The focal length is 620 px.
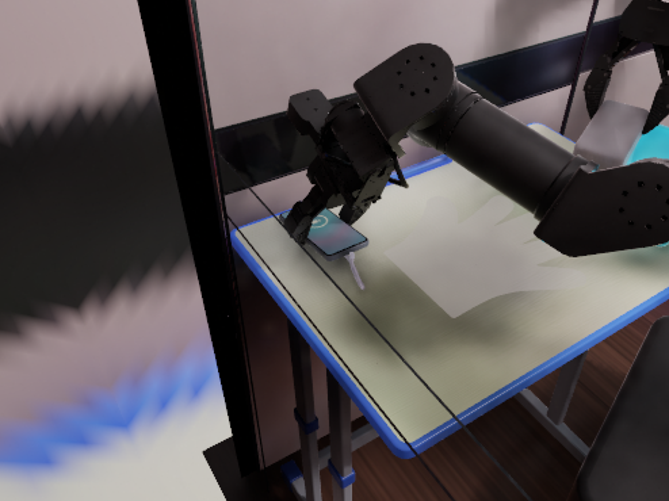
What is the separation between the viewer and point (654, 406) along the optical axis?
116.6cm

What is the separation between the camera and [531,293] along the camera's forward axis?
0.845 m

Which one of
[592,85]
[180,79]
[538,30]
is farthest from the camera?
[538,30]

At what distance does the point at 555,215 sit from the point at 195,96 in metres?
0.495

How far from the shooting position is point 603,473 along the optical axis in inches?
41.97

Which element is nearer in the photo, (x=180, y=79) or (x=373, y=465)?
(x=180, y=79)

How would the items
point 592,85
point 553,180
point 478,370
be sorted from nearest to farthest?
point 553,180 < point 478,370 < point 592,85

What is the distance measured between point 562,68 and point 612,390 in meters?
0.871

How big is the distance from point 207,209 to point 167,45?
258 mm

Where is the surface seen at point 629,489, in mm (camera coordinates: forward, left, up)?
(1042, -506, -411)

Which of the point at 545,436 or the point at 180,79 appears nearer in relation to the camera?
the point at 180,79

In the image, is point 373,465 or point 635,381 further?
point 373,465

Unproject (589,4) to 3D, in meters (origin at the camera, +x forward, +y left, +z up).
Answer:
(1.102, -0.467, 0.450)

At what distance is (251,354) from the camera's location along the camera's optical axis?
1.182m

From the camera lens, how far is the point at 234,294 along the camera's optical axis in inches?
40.14

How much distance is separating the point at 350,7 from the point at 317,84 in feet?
0.382

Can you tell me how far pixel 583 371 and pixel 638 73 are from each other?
0.777m

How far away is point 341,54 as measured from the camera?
0.895 m

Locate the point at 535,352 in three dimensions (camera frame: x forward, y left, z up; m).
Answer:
(0.764, -0.252, -0.128)

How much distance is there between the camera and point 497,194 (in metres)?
1.026

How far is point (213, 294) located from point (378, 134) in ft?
1.598

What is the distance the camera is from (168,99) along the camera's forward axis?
2.648 feet

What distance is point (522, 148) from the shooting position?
24.47 inches
